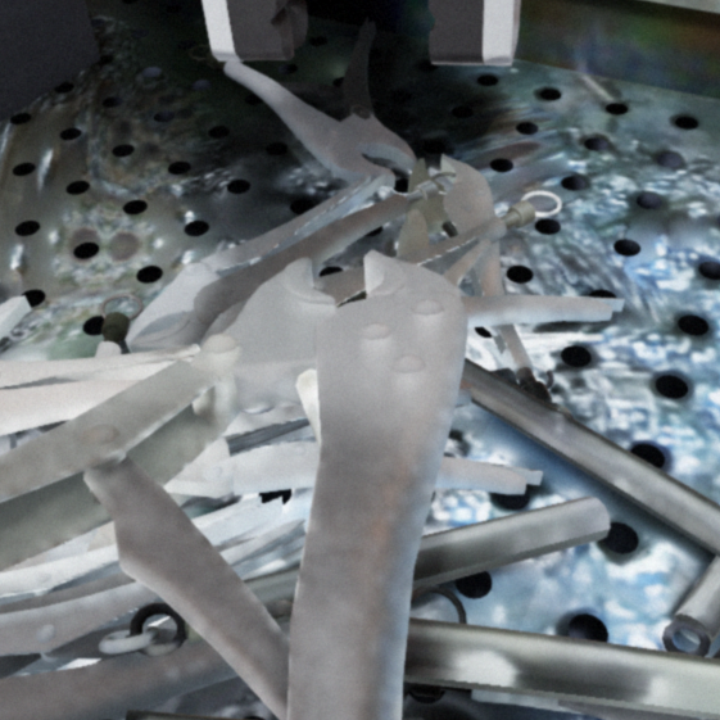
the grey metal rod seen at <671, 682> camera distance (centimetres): 30.5
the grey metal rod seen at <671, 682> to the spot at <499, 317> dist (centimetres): 20.3
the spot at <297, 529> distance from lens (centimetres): 34.4
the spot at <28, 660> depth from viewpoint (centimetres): 29.5
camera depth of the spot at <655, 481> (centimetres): 36.8
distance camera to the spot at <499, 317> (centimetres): 44.9
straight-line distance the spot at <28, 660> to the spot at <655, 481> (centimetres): 26.2
